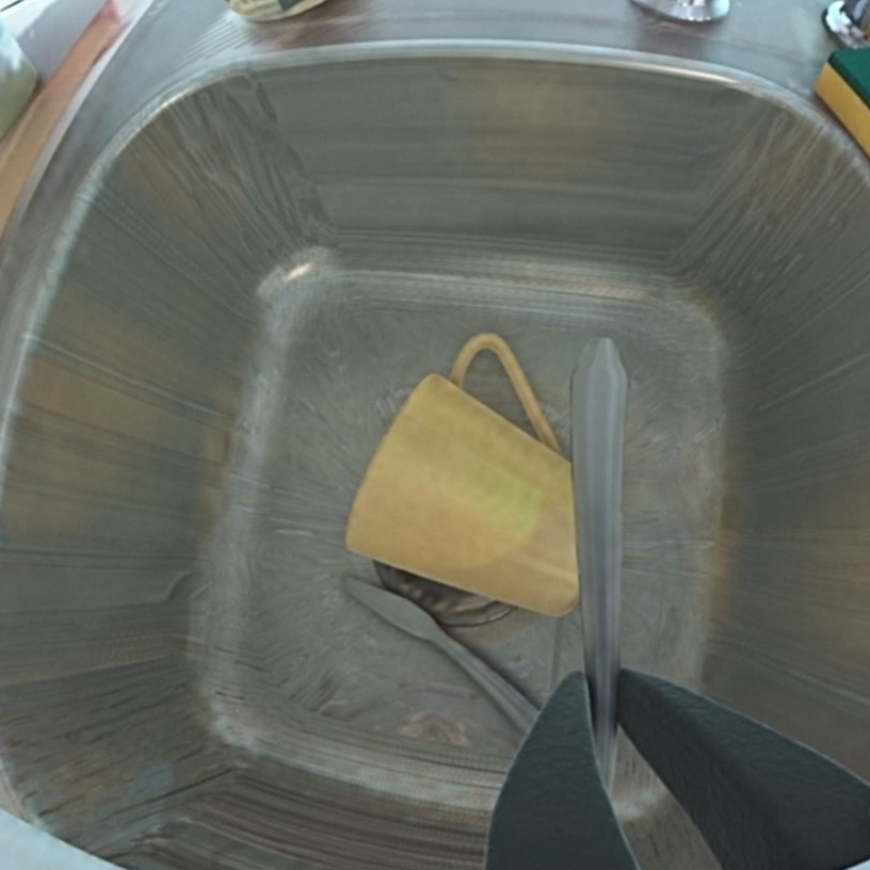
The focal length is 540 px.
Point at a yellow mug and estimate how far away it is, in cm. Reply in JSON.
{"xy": [518, 530], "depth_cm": 24.4}
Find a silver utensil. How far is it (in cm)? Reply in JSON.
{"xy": [592, 406], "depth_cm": 14.2}
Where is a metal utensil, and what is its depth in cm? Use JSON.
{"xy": [488, 677], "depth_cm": 29.6}
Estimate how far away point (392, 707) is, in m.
0.30
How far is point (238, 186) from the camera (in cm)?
27.9
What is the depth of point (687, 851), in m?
0.20
